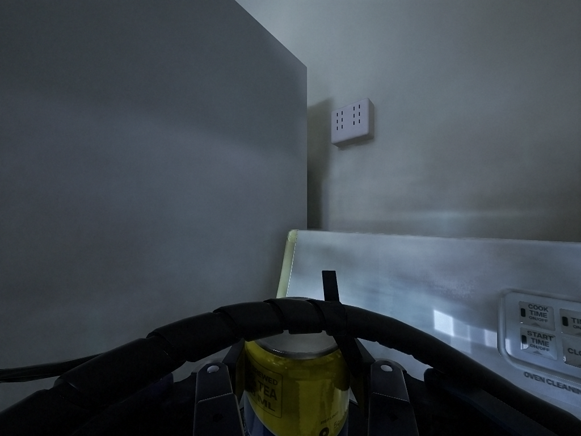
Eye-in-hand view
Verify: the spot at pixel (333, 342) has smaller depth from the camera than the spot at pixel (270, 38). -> Yes
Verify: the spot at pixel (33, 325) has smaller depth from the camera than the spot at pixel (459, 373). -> No
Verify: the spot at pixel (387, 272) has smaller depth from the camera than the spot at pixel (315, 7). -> Yes
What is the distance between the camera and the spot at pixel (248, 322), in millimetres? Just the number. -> 60
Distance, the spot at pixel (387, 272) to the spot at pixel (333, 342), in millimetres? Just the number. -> 163
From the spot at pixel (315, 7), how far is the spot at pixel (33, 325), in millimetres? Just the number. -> 831
